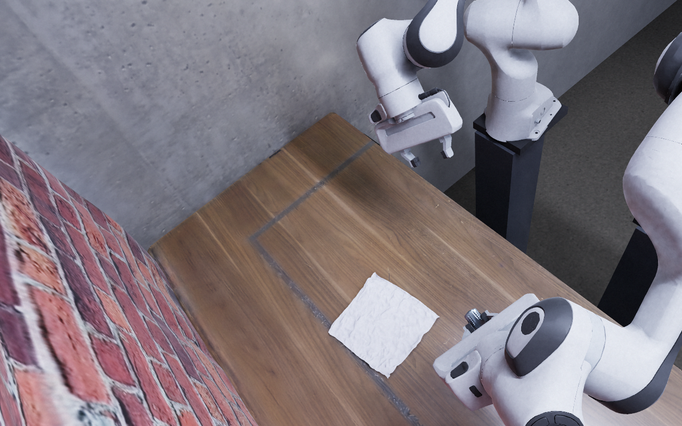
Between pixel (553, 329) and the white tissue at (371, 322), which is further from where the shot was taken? white tissue at (371, 322)
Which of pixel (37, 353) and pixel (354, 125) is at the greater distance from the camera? pixel (354, 125)
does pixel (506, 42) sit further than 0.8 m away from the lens yes
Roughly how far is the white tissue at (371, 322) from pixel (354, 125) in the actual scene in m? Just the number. 0.813
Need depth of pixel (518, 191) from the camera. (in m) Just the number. 1.533
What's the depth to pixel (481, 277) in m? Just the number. 1.166
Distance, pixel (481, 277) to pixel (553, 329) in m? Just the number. 0.610
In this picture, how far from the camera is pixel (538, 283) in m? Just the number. 1.125
